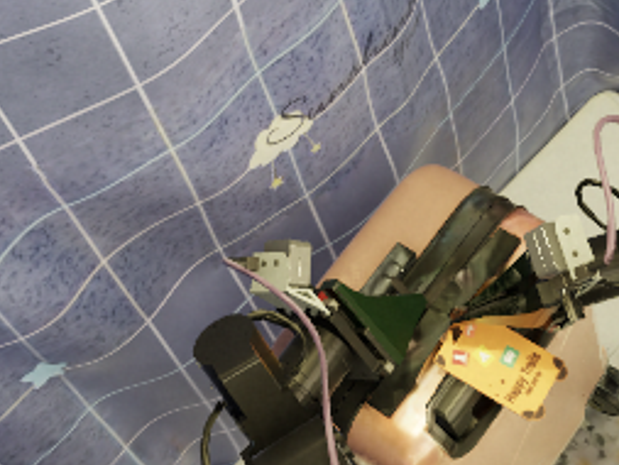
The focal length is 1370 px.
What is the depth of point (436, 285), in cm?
132.1
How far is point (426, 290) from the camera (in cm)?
132.1
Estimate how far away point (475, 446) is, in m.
1.311
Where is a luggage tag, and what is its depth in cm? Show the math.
Location: (522, 360)
Endpoints: (445, 330), (547, 392)
Size in pixels = √((547 − 445)² + (392 − 330)²) = 119 px
Real size ≈ 10.8 cm
Distance = focal length × real size / size in pixels = 1370 × 10.8 / 119 = 124.3 cm
